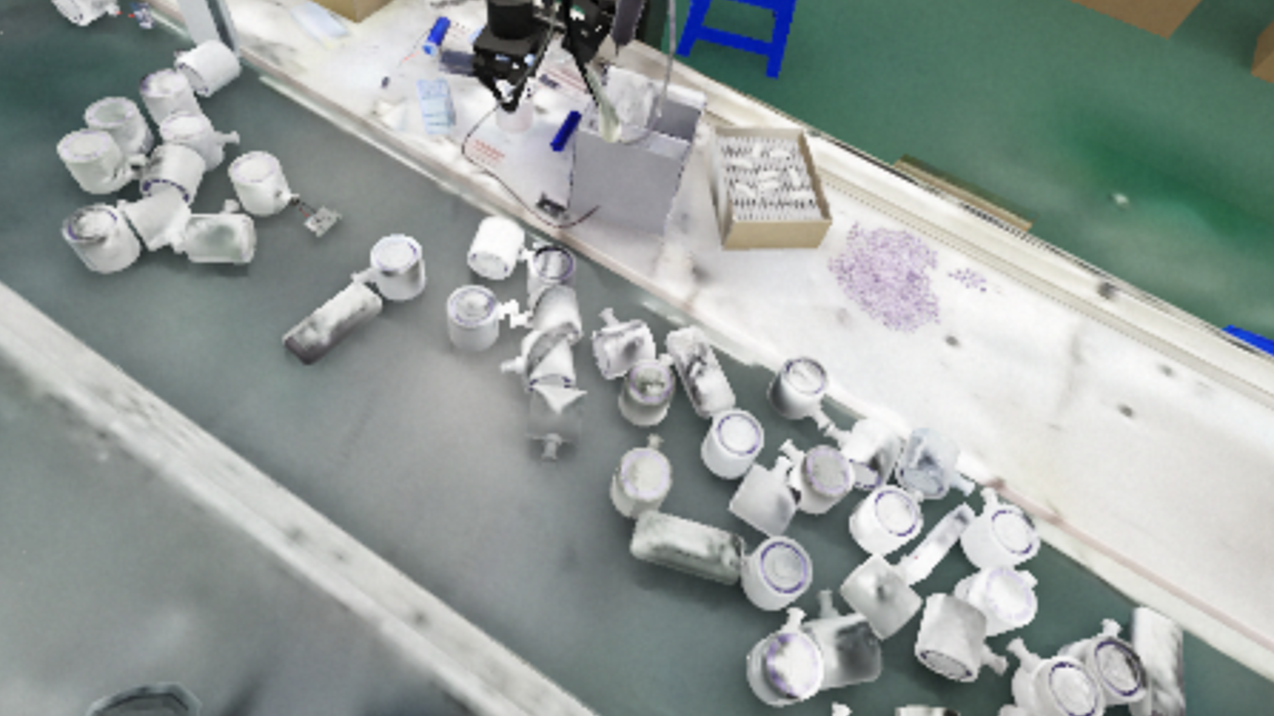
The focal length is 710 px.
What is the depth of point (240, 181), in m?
0.807
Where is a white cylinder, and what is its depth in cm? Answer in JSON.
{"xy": [785, 574], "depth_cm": 64.3}
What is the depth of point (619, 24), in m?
0.928
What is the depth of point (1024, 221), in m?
1.597
